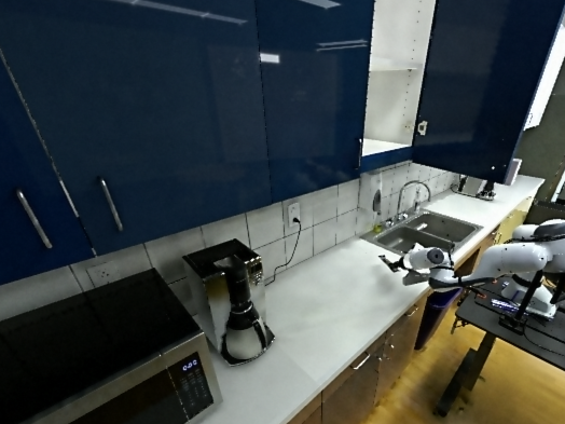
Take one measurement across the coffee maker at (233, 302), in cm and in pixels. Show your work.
Actual size: about 27.0 cm
Edge pixels: (197, 313), (265, 293)
Apparent size = sqrt((265 - 197)^2 + (313 - 293)^2) = 71 px
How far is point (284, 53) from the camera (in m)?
0.680
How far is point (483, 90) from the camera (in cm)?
100.8
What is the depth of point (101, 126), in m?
0.489
